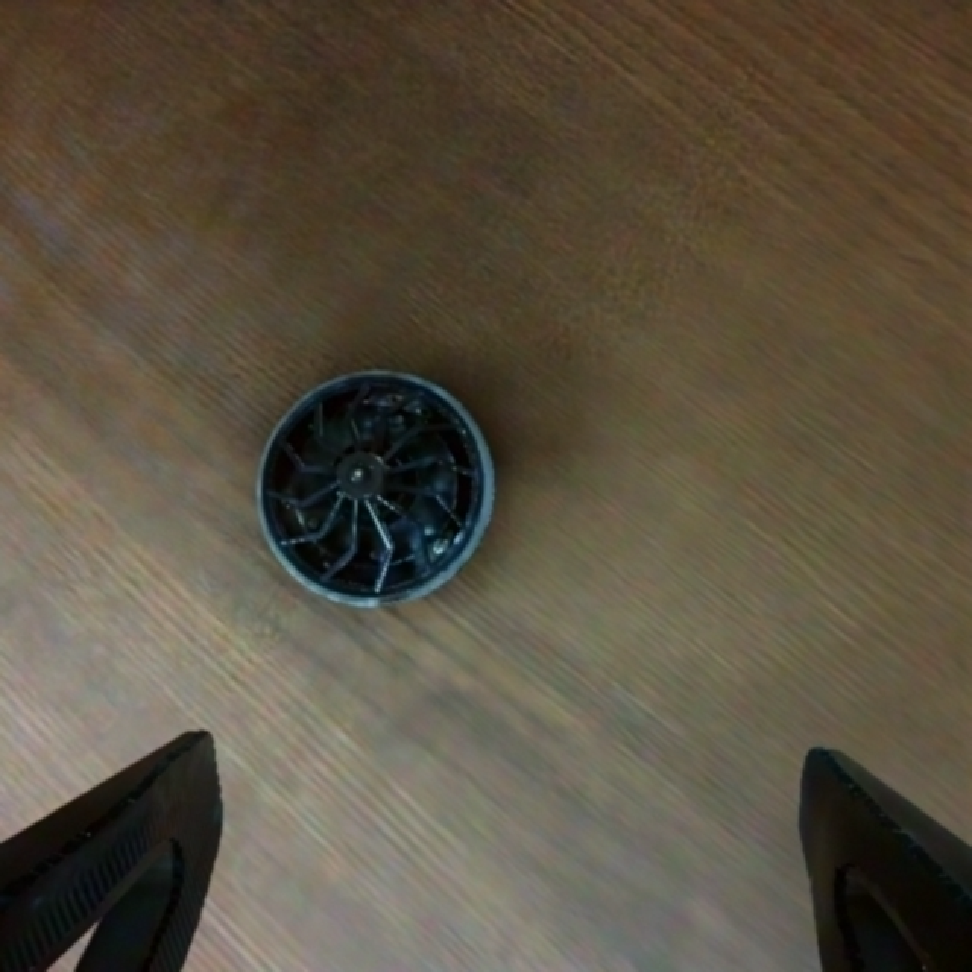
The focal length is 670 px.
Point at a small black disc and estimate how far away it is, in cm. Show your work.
Location: (372, 501)
Edge pixels: (257, 488), (493, 488)
Apparent size = 493 − 257 = 236 px
True size ≈ 5.1 cm
Depth = focal length × true size ÷ apparent size = 670 × 5.1 ÷ 236 = 14.5 cm
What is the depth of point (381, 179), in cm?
18.1
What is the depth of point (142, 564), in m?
0.169
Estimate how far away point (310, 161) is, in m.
0.183
